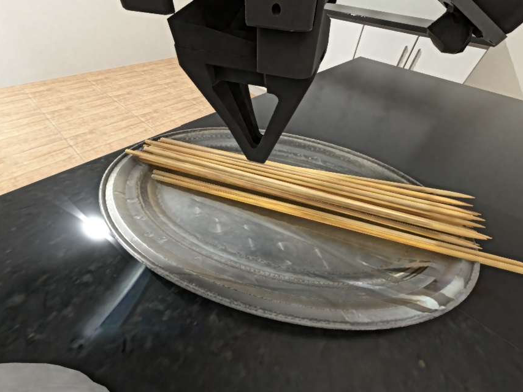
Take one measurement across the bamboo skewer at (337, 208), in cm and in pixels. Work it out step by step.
Actual span: about 32.6 cm
Edges: (125, 150), (481, 248)
Apparent span = sqrt((481 - 125)^2 + (248 - 150)^2) = 369 px
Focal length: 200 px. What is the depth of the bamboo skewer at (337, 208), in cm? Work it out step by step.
Depth = focal length * actual span / apparent span = 200 * 32.6 / 369 = 17.7 cm
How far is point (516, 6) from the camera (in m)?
0.067
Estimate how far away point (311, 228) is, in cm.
18.5
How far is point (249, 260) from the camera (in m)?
0.159
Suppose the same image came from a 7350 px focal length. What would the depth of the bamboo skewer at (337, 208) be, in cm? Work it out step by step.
Depth = focal length * actual span / apparent span = 7350 * 32.6 / 369 = 649.3 cm
